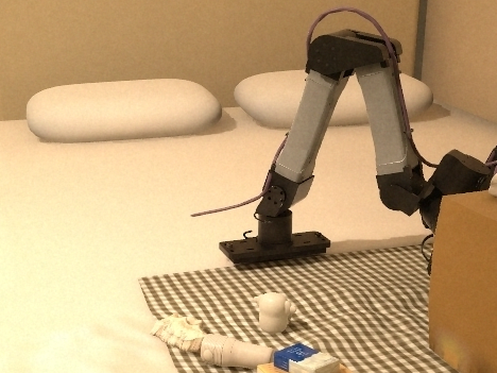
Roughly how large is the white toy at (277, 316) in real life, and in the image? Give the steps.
True span ~ 6.4 cm
Edges: (272, 292), (281, 332)
Span in pixels = sqrt((281 - 272)**2 + (332 - 292)**2) = 41 px
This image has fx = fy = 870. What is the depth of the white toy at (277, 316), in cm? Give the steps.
Distance from the camera = focal length * true span / span in pixels = 870 * 6.4 / 41 = 135.8 cm
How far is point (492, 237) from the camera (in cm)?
109.1
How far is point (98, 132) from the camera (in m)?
2.527
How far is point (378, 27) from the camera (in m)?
1.362
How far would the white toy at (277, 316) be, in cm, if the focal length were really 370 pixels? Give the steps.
Distance from the camera = focal length * true span / span in pixels = 370 * 6.4 / 41 = 57.8 cm
